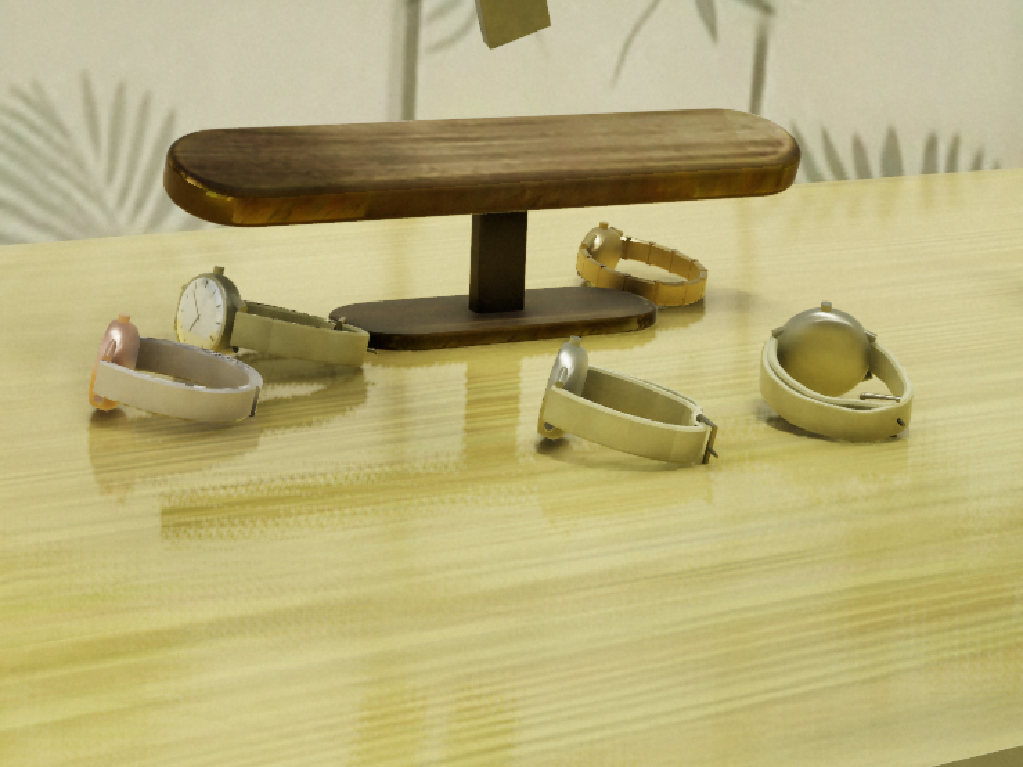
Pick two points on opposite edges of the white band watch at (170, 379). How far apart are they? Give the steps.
Physical size ≈ 5.4 cm
Opposite edges: (97, 355), (256, 408)
Size in the image = √((256 − 97)² + (408 − 355)²) = 168 px
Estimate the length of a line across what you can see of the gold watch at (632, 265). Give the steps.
Physical size ≈ 5.6 cm
Opposite edges: (580, 245), (704, 294)
Size in the image = √((704 − 580)² + (294 − 245)²) = 133 px
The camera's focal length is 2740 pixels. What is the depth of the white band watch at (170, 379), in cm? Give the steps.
Distance = focal length × physical size ÷ size in the image = 2740 × 5.4 ÷ 168 = 88.1 cm
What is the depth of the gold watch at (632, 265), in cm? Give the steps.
Distance = focal length × physical size ÷ size in the image = 2740 × 5.6 ÷ 133 = 115.4 cm
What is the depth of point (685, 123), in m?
1.079
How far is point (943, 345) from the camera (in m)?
1.049
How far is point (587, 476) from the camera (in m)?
0.854
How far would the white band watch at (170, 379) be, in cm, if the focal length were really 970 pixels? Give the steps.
Distance = focal length × physical size ÷ size in the image = 970 × 5.4 ÷ 168 = 31.2 cm
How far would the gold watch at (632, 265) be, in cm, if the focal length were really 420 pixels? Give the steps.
Distance = focal length × physical size ÷ size in the image = 420 × 5.6 ÷ 133 = 17.7 cm
